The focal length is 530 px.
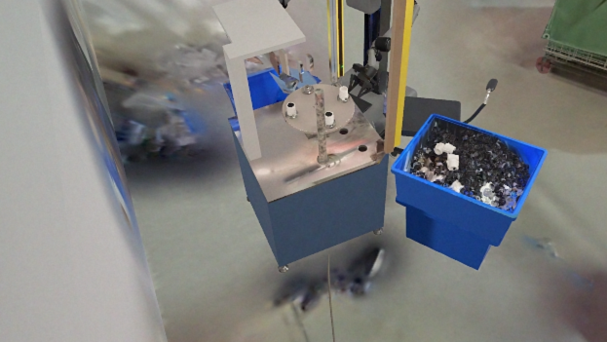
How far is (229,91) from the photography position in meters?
3.110

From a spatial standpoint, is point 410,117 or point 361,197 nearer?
point 361,197

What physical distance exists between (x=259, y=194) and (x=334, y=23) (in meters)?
0.816

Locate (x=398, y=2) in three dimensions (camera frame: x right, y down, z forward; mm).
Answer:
(304, -542, 1706)

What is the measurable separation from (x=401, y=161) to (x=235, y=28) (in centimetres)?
90.0

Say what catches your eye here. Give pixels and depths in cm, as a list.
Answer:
- crate (435,234): 252.7 cm
- machine (309,186): 214.3 cm
- blue parts bin (464,216): 223.9 cm
- yellow safety light curtain (396,55): 186.0 cm

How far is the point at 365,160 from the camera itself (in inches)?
87.33

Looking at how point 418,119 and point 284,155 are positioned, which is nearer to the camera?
point 284,155

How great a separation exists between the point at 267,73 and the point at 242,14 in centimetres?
118.1

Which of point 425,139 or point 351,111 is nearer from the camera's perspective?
point 351,111

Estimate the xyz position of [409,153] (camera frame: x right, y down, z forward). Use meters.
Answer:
(0.472, -0.078, 2.354)

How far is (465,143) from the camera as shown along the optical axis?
2.337 metres

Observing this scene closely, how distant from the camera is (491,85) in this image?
2.578 m

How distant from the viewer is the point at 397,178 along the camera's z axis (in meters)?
2.318

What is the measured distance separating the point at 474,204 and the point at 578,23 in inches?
62.42

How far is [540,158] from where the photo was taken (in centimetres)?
223.2

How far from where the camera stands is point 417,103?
2.816 metres

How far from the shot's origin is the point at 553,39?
10.344 feet
